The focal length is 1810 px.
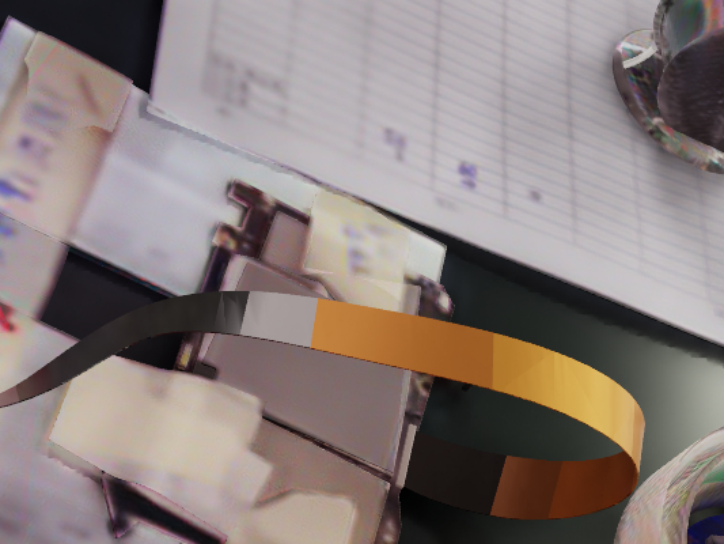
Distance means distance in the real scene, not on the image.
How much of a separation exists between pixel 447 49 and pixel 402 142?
1.62 inches

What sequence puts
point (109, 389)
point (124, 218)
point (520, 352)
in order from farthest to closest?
point (124, 218)
point (109, 389)
point (520, 352)

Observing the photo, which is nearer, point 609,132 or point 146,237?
point 146,237

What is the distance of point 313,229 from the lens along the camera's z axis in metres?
0.408

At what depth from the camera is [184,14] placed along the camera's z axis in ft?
1.414

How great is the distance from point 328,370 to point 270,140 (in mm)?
64

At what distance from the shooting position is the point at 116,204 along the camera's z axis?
389mm

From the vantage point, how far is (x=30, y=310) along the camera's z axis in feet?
1.189

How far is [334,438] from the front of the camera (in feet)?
1.240

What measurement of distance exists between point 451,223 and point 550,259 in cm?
2.8

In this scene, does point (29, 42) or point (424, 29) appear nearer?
point (29, 42)

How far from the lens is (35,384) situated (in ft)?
1.080

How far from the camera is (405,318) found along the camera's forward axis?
13.10 inches

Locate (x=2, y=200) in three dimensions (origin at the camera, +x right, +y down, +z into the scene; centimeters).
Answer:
(-7.4, -1.5, 37.4)

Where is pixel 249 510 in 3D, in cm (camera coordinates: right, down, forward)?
(-2.2, 4.7, 35.6)

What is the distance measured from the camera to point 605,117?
0.491m

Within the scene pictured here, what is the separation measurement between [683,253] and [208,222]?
0.459 feet

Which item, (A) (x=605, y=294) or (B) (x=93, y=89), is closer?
(B) (x=93, y=89)

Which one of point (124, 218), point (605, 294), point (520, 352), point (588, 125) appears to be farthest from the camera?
point (588, 125)

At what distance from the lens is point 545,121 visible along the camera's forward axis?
0.477m

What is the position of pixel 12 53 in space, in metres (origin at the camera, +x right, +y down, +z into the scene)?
(-0.077, -0.048, 0.398)

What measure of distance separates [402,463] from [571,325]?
0.249 feet

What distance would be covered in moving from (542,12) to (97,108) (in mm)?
154
